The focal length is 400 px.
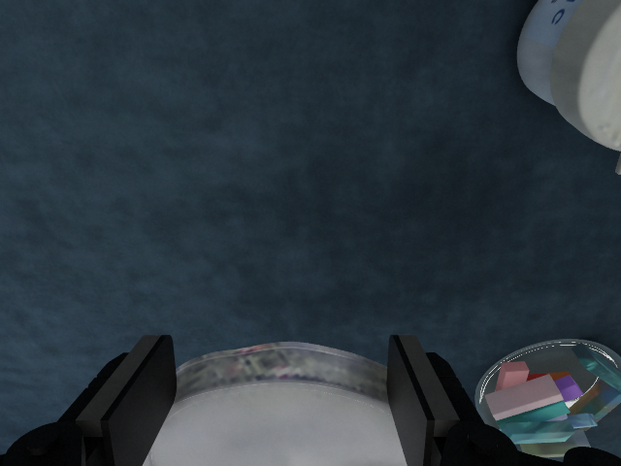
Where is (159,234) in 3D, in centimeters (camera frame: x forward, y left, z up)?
(20.5, 7.7, -0.1)

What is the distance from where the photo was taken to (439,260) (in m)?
0.215

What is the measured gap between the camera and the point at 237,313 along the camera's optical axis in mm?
236

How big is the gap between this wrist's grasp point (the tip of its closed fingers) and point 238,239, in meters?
0.100

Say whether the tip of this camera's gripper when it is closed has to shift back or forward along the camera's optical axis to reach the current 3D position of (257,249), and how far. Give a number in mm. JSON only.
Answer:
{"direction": "forward", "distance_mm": 93}

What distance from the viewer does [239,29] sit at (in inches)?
6.02

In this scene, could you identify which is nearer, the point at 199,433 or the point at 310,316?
the point at 199,433

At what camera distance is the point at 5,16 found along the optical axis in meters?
0.150

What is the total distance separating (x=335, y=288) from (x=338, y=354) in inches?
4.10

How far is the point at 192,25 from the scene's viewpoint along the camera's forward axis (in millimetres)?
152

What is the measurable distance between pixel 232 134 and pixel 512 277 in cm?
16.7

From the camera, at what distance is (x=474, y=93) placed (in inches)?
6.56

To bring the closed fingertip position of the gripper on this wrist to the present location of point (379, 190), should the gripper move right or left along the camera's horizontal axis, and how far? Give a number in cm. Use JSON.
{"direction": "right", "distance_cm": 4.2}

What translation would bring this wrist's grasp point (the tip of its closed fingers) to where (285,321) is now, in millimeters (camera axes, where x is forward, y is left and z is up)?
(123, 6, -15)

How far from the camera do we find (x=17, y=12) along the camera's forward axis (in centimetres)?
14.9

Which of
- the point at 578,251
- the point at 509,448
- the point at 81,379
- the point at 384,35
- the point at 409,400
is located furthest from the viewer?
the point at 81,379

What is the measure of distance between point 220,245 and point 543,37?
16.3 centimetres

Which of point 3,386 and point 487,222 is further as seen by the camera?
point 3,386

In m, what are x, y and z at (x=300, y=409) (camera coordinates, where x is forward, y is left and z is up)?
(0.120, 0.003, -0.053)

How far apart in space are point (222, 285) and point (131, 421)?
0.443ft

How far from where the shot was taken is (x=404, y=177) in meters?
0.188

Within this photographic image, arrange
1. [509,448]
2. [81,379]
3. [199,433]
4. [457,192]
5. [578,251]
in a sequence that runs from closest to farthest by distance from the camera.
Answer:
[509,448] → [199,433] → [457,192] → [578,251] → [81,379]

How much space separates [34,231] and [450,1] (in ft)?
0.711

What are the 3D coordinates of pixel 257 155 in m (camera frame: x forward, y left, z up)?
(0.181, 0.024, 0.035)

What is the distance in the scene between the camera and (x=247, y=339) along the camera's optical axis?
24.9 cm
